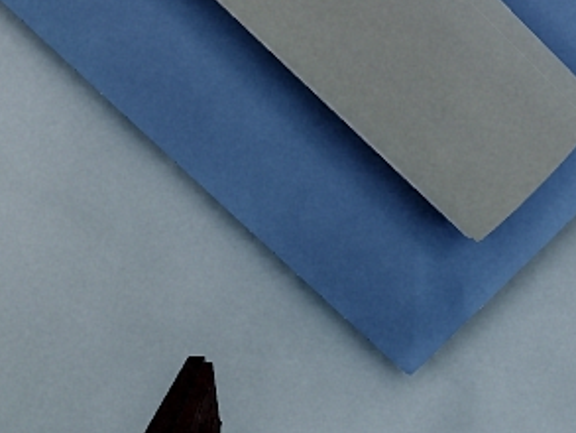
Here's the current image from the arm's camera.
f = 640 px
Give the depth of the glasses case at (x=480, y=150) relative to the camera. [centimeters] Approximately 16.5 centimeters.
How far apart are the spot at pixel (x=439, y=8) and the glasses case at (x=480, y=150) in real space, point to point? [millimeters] Approximately 38 millimeters.
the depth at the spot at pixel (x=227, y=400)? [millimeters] Approximately 229 millimeters.
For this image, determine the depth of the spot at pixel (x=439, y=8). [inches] Approximately 6.4 inches.
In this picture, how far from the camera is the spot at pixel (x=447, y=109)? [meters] Approximately 0.164 meters.
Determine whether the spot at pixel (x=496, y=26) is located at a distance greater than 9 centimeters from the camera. Yep.
